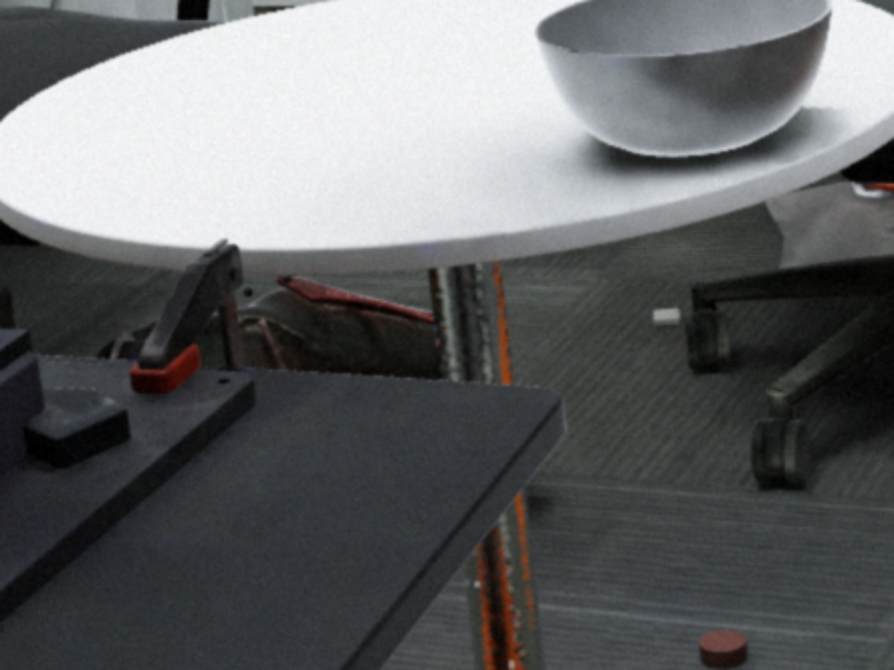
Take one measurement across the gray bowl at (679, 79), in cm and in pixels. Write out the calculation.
Physical size ≈ 15.2 cm
Edge pixels: (547, 67), (818, 67)
Size in pixels = 818 - 547 = 271 px
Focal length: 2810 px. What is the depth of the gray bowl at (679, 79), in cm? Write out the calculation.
Distance from the camera = focal length * physical size / size in pixels = 2810 * 15.2 / 271 = 157.6 cm
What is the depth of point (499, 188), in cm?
159.4
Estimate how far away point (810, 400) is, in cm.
313.6
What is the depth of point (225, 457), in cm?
125.5
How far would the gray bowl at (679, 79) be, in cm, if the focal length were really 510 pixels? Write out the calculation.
Distance from the camera = focal length * physical size / size in pixels = 510 * 15.2 / 271 = 28.6 cm
